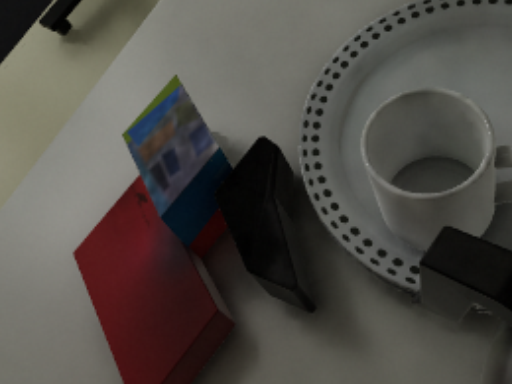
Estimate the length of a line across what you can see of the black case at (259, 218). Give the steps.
Real size ≈ 11.0 cm
Opposite edges: (248, 150), (273, 297)
Apparent size = √((273 − 248)² + (297 − 150)²) = 149 px
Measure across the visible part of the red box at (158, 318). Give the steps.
Real size ≈ 14.7 cm
Opposite edges: (103, 216), (192, 381)
Apparent size = √((192 − 103)² + (381 − 216)²) = 187 px
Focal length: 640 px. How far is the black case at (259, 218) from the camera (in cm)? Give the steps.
Distance from the camera = focal length × real size / apparent size = 640 × 11.0 / 149 = 47.2 cm
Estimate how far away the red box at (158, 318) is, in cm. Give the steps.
Distance from the camera = focal length × real size / apparent size = 640 × 14.7 / 187 = 50.3 cm
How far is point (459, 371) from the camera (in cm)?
41.0
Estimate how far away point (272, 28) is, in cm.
62.4
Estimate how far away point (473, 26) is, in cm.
52.2
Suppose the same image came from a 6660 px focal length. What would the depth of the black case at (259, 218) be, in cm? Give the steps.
Distance from the camera = focal length × real size / apparent size = 6660 × 11.0 / 149 = 491.7 cm
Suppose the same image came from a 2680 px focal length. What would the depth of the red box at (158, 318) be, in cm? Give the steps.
Distance from the camera = focal length × real size / apparent size = 2680 × 14.7 / 187 = 210.7 cm
